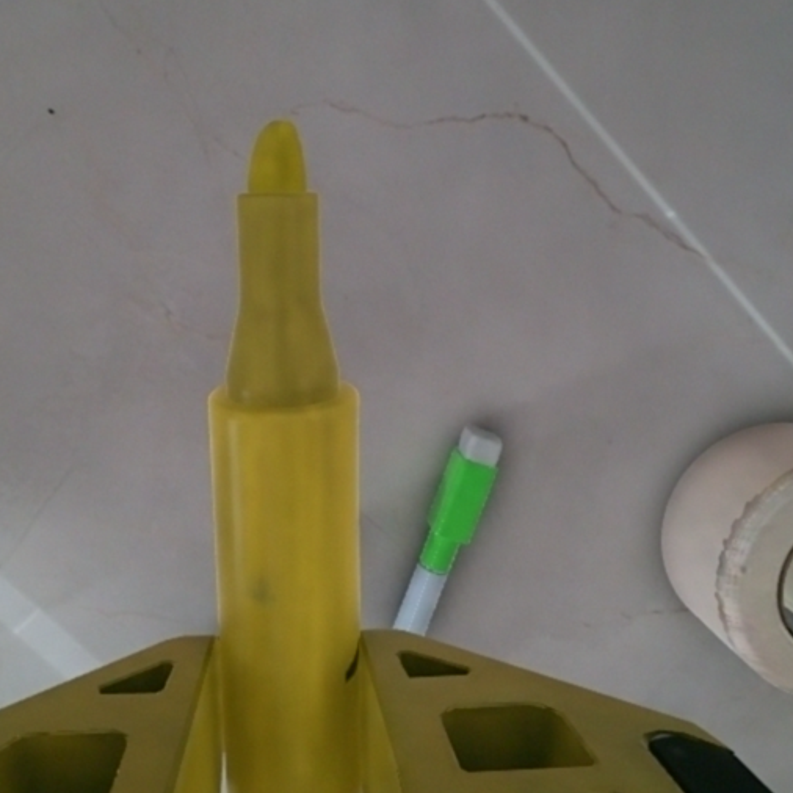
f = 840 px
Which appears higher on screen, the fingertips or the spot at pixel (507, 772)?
The fingertips

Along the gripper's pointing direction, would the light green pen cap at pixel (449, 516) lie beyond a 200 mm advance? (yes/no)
No

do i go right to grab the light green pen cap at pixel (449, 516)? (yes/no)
Yes

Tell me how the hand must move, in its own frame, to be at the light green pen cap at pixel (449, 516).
Right: 45 mm, down: 70 mm, forward: 121 mm

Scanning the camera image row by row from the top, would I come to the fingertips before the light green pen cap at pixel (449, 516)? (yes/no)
No

